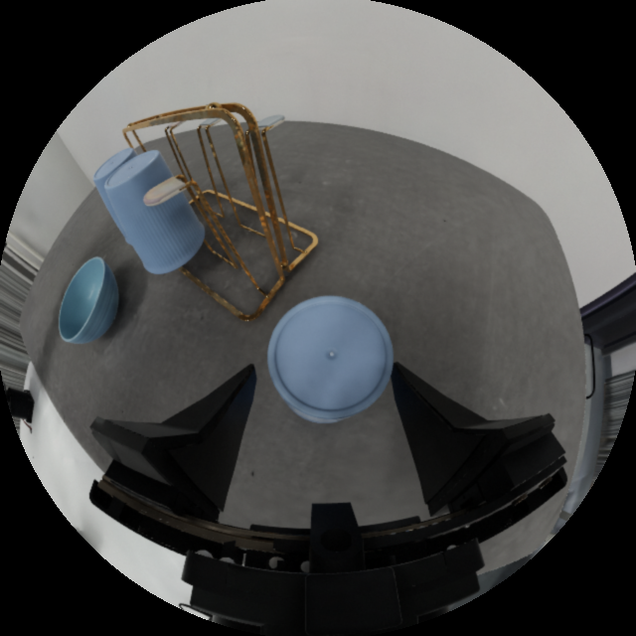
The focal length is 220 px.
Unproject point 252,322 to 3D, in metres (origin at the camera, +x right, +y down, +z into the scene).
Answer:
(-0.065, 0.004, 0.215)

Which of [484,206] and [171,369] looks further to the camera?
[484,206]

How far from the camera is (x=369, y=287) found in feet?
0.750

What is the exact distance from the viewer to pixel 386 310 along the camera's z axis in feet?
0.720

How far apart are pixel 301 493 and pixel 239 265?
24.6 centimetres

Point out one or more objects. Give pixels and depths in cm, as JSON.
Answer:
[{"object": "blue cup", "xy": [327, 358], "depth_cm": 9.5}, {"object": "blue bowl", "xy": [93, 317], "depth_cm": 16.1}, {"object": "gold wire cup rack", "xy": [245, 154], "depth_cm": 9.1}]

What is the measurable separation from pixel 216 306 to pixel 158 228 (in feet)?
0.340

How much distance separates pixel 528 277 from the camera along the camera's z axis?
240mm

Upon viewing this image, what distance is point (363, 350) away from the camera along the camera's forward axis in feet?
0.315

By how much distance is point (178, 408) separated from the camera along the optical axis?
7.17 inches

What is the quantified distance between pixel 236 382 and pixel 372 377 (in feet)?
0.202

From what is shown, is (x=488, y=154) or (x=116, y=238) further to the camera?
(x=488, y=154)

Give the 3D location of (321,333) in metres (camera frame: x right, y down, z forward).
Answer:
(0.002, 0.007, 0.099)

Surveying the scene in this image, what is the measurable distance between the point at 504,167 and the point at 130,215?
0.706 meters

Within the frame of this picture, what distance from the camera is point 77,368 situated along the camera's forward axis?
0.617 ft

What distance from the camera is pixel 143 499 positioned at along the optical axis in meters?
0.036

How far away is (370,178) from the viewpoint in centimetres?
30.1

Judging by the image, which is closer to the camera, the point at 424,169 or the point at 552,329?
the point at 552,329
